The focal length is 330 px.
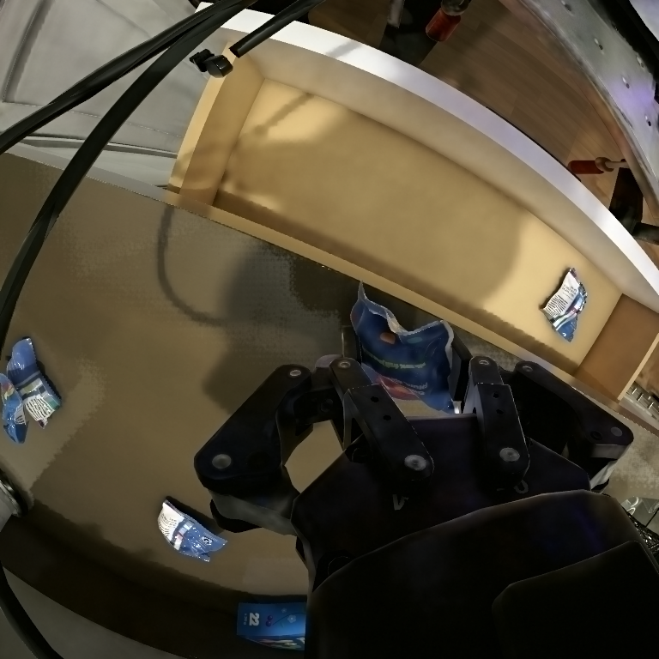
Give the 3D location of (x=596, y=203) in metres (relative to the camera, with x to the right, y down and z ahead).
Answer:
(0.213, -0.100, 0.190)

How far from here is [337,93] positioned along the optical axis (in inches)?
9.35

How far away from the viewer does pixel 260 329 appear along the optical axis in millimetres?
188

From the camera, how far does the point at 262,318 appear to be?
0.185 m

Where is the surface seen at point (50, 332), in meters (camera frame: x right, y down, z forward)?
(-0.213, 0.002, 0.190)

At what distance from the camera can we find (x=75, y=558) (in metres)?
0.363

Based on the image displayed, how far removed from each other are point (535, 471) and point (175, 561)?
446 mm

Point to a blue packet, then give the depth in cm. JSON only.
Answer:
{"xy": [183, 541], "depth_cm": 26.6}

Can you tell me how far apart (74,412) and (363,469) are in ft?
0.895

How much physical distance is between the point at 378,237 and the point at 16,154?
33.4 cm

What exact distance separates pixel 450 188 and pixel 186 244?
264mm

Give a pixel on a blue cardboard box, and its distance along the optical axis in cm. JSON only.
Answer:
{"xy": [287, 631], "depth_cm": 29.9}

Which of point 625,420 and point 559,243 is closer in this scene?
point 625,420

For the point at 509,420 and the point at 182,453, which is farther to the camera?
the point at 182,453

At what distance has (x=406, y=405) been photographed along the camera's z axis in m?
0.210

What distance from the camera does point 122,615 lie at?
324mm

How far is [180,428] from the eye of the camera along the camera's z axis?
22.1 centimetres

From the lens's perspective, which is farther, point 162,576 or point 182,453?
point 162,576

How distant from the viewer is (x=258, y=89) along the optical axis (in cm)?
26.1
